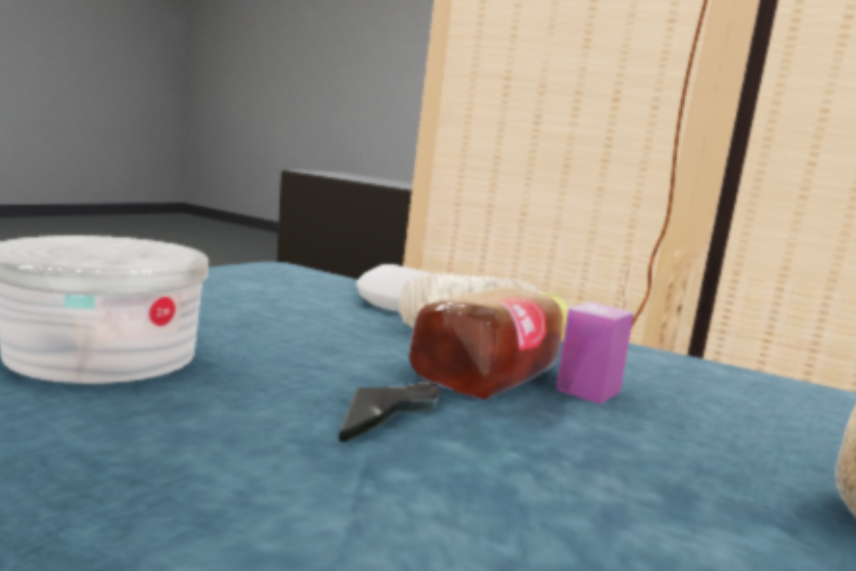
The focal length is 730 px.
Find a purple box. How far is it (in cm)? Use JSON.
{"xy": [606, 348], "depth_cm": 42.4}
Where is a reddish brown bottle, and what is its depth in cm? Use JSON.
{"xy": [461, 332], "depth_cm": 41.9}
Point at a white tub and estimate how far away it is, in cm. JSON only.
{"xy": [124, 330], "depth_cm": 37.3}
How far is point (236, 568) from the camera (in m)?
0.236
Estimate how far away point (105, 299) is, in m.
0.363
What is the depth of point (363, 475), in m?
0.309
